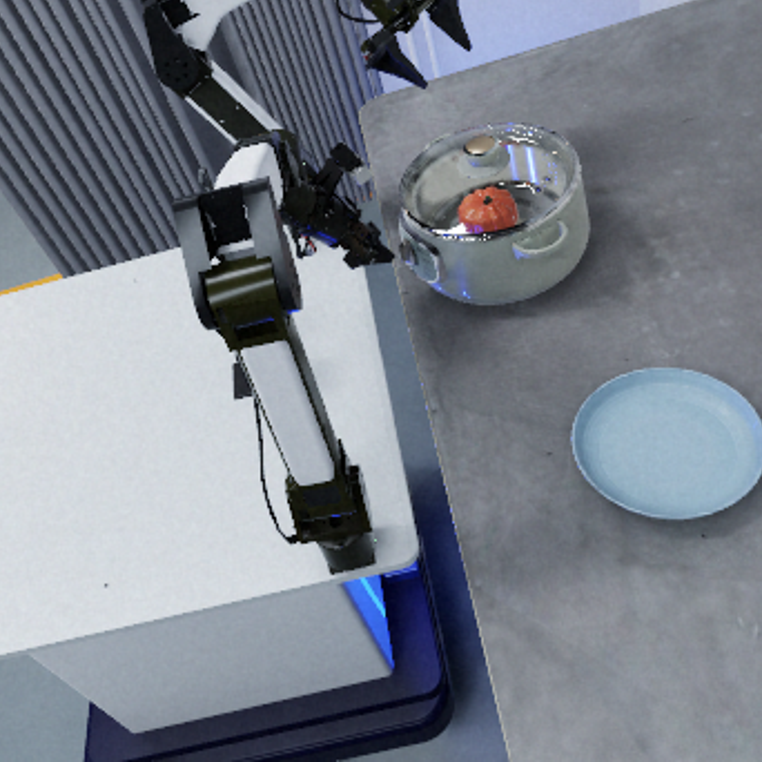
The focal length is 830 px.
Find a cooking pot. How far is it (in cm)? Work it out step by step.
Location: (535, 246)
Edges: (410, 268), (590, 225)
Size in the image = √((590 - 410)² + (268 - 225)²) = 185 px
Real size ≈ 24.4 cm
Distance from the camera = focal length · real size / size in the image = 830 · 24.4 / 185 = 109.5 cm
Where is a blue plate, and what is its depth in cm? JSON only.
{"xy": [714, 431], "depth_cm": 91.8}
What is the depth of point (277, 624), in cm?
126.0
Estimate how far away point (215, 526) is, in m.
1.008
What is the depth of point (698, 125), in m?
1.272
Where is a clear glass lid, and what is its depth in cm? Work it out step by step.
Location: (484, 161)
Edges: (403, 208), (575, 151)
Size in the image = √((575 - 403)² + (208 - 151)²) = 181 px
Real size ≈ 23.5 cm
Distance from the camera = focal length · real size / size in the image = 830 · 23.5 / 181 = 107.8 cm
